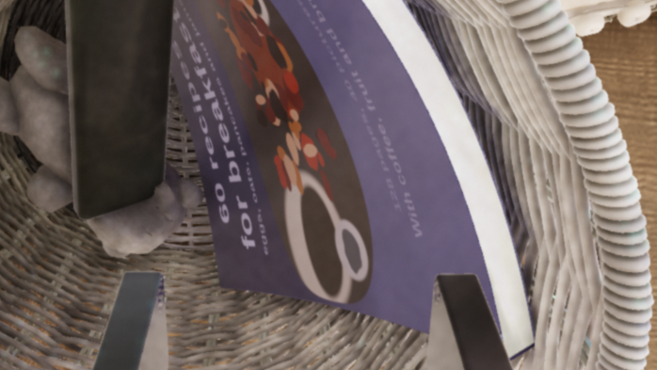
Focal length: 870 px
> In terms of depth, which comes first from the camera: the surface at <492, 134> or the surface at <216, 9>?
surface at <492, 134>
> Give me the range from the camera to the surface at <120, 186>. [inches] Digits only.
15.7
> Looking at this photo, what's the depth of the surface at <339, 239>? [inches] Digits only.
12.9
> How far from the camera would you say the surface at <424, 365> is? [inches] Digits only.
12.1
> Work out how far the surface at <376, 93> is from the camera's viewpoint. [inches] Digits only.
10.0
> What's the distance from my viewpoint to the surface at <285, 140>? [inches] Digits only.
13.6
